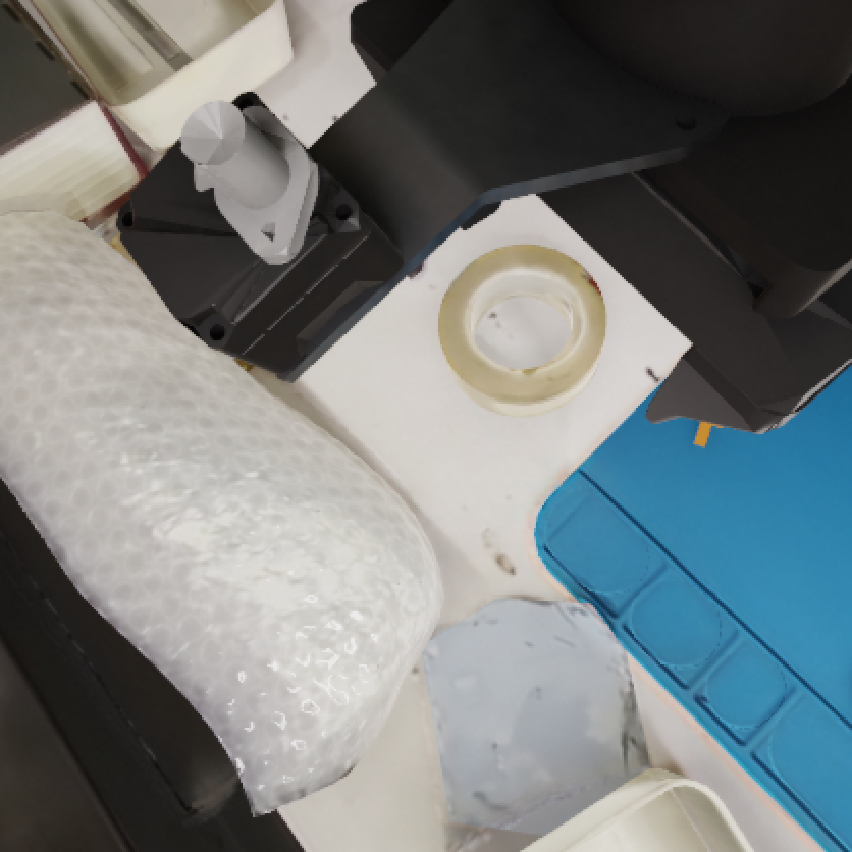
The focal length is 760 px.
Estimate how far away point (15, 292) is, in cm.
27.8
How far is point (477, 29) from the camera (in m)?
0.121
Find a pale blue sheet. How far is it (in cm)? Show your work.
Location: (510, 669)
Endpoints: (436, 731), (635, 697)
Size in pixels = sqrt((635 - 436)^2 + (731 - 697)^2) = 202 px
Actual size: about 7.0 cm
Distance from the camera = focal length * actual size / size in pixels = 760 * 7.0 / 202 = 26.3 cm
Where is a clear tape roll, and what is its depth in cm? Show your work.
Location: (524, 274)
Endpoints: (522, 244), (522, 417)
Size in pixels = 417 - 244 = 173 px
Actual size: about 6.7 cm
Distance from the camera = focal length * actual size / size in pixels = 760 * 6.7 / 173 = 29.4 cm
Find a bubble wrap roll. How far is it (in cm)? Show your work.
Location: (3, 333)
Endpoints: (50, 550), (263, 385)
Size in pixels = sqrt((263 - 50)^2 + (550 - 385)^2) = 269 px
Actual size: about 9.1 cm
Distance from the camera = focal length * actual size / size in pixels = 760 * 9.1 / 269 = 25.7 cm
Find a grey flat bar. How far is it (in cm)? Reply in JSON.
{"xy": [145, 23], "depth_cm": 36.5}
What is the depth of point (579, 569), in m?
0.278
